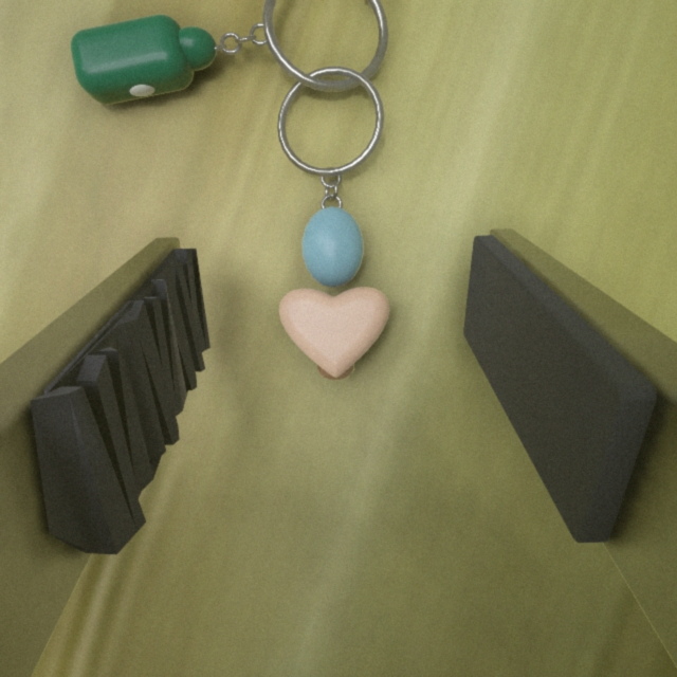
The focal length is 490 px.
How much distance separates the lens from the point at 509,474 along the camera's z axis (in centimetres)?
10.8

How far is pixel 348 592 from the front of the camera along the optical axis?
10.8 cm

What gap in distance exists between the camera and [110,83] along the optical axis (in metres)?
0.10

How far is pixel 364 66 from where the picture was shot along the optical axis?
0.11m

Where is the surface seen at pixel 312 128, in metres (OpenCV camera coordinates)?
(-0.006, -0.046, 0.108)

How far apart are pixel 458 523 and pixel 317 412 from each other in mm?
39

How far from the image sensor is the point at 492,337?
0.245ft

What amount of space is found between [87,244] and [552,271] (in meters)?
0.09

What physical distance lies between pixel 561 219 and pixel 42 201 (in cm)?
11.4

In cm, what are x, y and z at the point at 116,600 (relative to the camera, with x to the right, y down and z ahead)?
(-4.8, 5.7, 10.7)

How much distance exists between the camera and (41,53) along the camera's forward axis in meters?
0.11

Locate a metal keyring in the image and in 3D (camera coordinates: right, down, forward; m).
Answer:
(268, 16), at (-0.014, -0.066, 0.101)

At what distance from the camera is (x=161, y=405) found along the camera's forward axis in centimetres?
6.3

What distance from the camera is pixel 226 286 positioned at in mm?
108

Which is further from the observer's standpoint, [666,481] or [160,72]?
[160,72]

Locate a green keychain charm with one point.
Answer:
(144,52)

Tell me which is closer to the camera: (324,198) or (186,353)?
(186,353)

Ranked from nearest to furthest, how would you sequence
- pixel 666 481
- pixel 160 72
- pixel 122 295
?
1. pixel 666 481
2. pixel 122 295
3. pixel 160 72

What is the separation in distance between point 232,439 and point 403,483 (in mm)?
39
